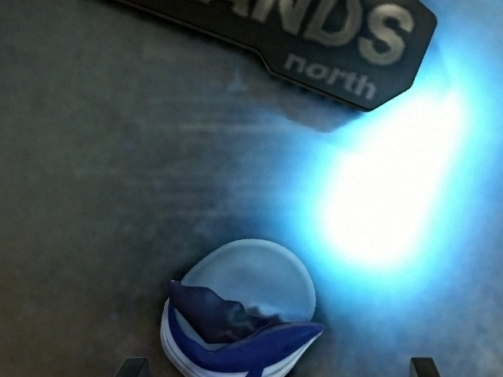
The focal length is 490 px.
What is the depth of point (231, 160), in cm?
20.7
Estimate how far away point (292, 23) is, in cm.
19.2
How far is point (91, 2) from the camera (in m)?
0.197
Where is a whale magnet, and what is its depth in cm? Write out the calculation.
Pixel: (255, 302)
Edge pixels: (173, 364), (309, 276)
Size in the image = √((309 − 173)² + (364 − 276)²) = 162 px
Real size ≈ 6.9 cm
Depth = focal length × real size ÷ size in the image = 490 × 6.9 ÷ 162 = 20.9 cm
